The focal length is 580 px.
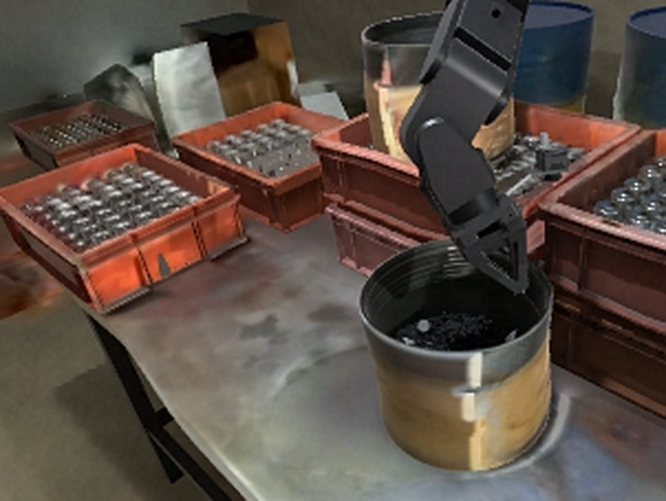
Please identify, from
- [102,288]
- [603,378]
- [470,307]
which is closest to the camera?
[603,378]

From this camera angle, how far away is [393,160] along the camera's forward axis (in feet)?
2.678

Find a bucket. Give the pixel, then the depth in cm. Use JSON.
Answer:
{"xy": [462, 418], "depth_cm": 60.0}

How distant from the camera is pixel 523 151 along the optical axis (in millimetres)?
876

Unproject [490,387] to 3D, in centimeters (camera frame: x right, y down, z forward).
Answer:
(16.5, 14.2, 58.2)

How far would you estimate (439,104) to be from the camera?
50.9 centimetres

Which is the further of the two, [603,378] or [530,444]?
[603,378]

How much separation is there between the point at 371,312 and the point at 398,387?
108 mm

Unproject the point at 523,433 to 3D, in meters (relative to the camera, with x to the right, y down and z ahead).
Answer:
(0.222, 0.211, 0.638)

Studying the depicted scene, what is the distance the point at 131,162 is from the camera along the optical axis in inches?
54.82

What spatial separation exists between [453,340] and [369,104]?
37.1 centimetres

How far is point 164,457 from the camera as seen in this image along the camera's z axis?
64.82 inches

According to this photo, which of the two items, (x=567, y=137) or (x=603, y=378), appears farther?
(x=567, y=137)

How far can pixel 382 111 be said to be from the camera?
844 millimetres

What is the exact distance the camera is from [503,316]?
0.753 m

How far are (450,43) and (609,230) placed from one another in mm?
258

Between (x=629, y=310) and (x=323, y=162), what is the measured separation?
0.532 metres

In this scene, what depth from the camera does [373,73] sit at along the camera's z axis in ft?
2.727
